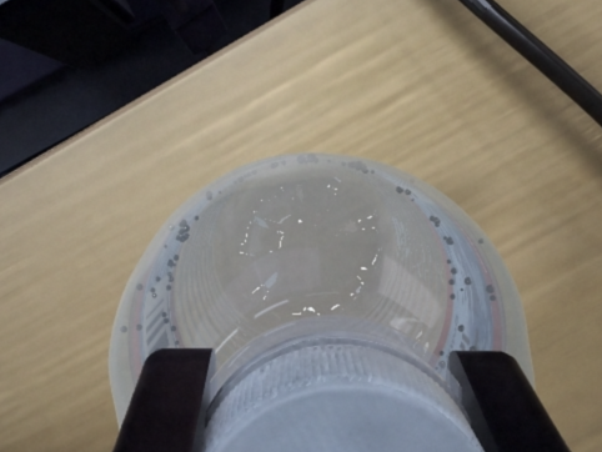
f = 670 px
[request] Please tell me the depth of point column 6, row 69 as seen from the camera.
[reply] 93.1 centimeters.
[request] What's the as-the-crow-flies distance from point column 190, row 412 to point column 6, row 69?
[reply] 98.7 centimeters.
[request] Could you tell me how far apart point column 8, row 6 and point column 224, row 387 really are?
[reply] 27.1 centimeters.
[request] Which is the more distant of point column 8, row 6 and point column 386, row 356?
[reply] Point column 8, row 6.
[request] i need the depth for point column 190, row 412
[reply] 6.1 centimeters.
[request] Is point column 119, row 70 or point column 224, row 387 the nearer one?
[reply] Point column 224, row 387.
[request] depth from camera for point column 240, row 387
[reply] 6.2 centimeters.
